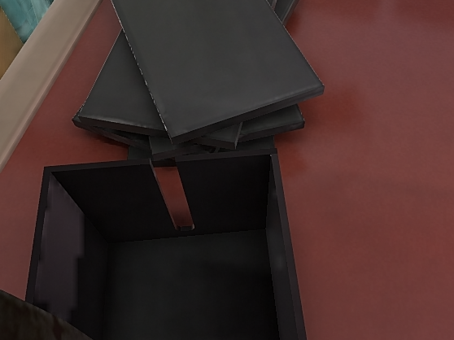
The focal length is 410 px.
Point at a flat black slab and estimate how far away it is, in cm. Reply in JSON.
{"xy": [245, 67], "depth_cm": 22.7}
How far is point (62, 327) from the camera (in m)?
0.069
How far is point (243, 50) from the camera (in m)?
0.232
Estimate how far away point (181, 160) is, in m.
0.163
